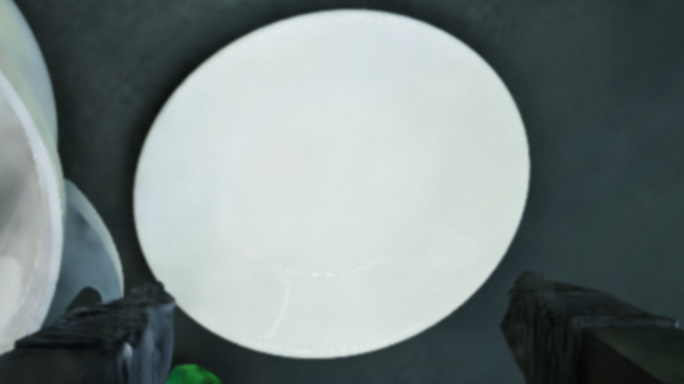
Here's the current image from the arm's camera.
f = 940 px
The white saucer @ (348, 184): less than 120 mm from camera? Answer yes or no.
no
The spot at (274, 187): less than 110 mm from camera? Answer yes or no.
no
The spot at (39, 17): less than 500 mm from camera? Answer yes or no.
yes
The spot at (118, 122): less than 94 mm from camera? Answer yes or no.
no
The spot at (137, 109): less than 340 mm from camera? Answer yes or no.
yes
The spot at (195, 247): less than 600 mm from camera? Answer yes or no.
yes
